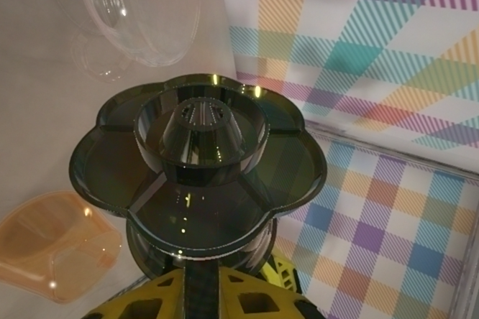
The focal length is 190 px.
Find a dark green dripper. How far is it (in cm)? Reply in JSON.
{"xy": [209, 172], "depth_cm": 5.8}
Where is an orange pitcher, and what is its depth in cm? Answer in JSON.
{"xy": [60, 241], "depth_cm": 16.5}
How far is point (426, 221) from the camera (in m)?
0.655
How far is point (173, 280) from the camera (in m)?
0.069
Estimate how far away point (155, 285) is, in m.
0.066
